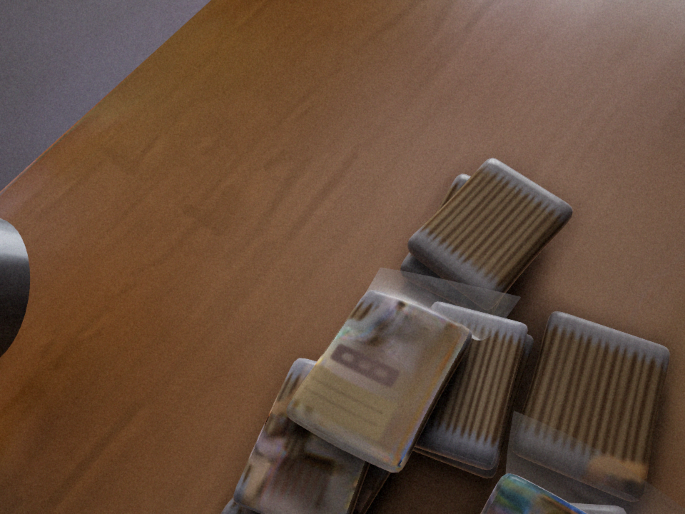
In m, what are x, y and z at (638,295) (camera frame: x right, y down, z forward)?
(0.152, 0.020, 0.288)

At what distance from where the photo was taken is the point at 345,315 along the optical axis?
0.305 meters

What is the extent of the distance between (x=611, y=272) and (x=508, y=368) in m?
0.092

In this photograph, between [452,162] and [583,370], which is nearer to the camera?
[583,370]

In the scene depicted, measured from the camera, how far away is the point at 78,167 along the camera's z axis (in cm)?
37.9

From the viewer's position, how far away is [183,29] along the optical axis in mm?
427

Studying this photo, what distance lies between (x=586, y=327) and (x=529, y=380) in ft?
0.123

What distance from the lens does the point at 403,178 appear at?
340mm

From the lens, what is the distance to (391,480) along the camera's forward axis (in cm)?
26.5

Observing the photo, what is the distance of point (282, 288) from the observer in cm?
31.8

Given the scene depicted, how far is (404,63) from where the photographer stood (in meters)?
0.381

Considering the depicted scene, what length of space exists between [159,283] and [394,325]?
0.154 meters

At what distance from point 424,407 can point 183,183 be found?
0.710 ft

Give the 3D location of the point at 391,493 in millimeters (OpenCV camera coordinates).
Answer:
(23, 110, 262)

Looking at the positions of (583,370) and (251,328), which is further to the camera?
(251,328)

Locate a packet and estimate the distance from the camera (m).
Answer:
(474, 234), 0.281 m

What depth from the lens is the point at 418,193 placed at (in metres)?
0.334

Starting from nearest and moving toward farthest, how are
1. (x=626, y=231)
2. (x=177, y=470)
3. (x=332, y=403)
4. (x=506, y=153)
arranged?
(x=332, y=403)
(x=177, y=470)
(x=626, y=231)
(x=506, y=153)
